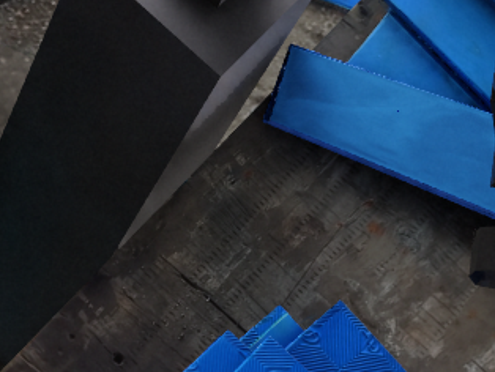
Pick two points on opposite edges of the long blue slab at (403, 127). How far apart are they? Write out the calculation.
Real span ≈ 7.3 cm
Edges: (386, 170), (419, 89)
Span in pixels = sqrt((419 - 386)^2 + (170 - 89)^2) = 87 px
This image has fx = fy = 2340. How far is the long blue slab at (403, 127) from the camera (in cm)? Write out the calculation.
Distance from the camera = focal length * real span / span in pixels = 2340 * 7.3 / 87 = 196.3 cm
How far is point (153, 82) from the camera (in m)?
1.790
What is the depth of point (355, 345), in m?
1.704
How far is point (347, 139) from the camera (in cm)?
184.5
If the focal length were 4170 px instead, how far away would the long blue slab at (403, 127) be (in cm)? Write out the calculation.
Distance from the camera = focal length * real span / span in pixels = 4170 * 7.3 / 87 = 349.9 cm
